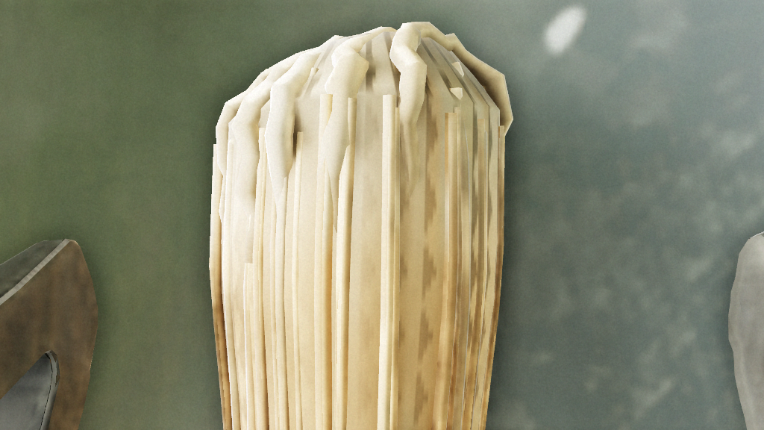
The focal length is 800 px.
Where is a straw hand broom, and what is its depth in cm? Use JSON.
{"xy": [352, 212], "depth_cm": 9.0}
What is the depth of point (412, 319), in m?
0.093
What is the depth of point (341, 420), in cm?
9.3
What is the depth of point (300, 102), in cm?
9.1
